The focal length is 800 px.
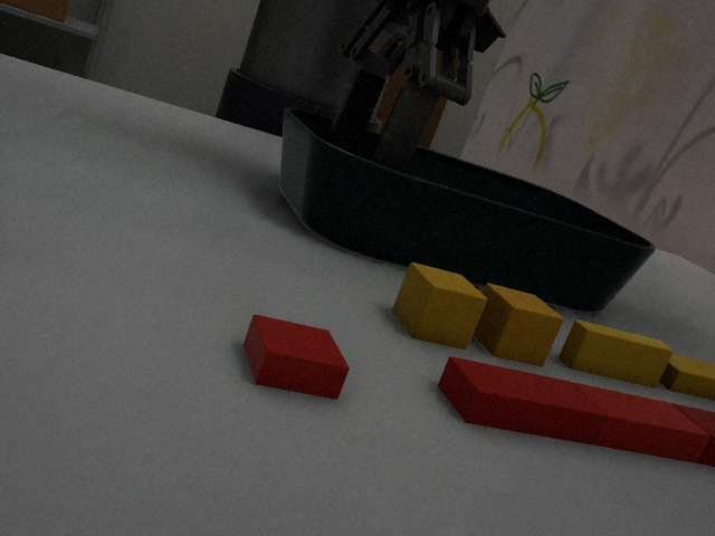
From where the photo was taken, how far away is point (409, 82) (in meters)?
0.465

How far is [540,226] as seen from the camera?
46.5 cm

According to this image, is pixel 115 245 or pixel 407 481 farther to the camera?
pixel 115 245

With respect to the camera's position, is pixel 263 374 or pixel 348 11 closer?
pixel 263 374

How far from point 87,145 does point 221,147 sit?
0.156 metres

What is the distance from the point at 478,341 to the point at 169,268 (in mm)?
149

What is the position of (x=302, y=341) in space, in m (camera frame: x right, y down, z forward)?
(-0.019, 0.025, 0.271)

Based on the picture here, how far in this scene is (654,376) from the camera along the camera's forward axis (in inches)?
16.03

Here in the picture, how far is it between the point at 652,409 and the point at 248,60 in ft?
2.058

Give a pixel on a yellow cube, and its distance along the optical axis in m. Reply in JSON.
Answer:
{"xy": [509, 332], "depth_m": 0.365}

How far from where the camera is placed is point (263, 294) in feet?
1.118

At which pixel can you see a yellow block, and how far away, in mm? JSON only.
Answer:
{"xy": [647, 364], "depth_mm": 403}

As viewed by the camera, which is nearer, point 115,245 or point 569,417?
point 569,417

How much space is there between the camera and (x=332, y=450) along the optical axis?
0.234 meters

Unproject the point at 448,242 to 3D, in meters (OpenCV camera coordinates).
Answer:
(0.053, -0.015, 0.460)

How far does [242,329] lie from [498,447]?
4.01 inches

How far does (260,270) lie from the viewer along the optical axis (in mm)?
370

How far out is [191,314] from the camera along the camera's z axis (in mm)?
294

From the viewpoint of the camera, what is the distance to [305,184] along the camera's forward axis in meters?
0.465

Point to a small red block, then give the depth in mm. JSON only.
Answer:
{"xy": [306, 369], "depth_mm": 260}
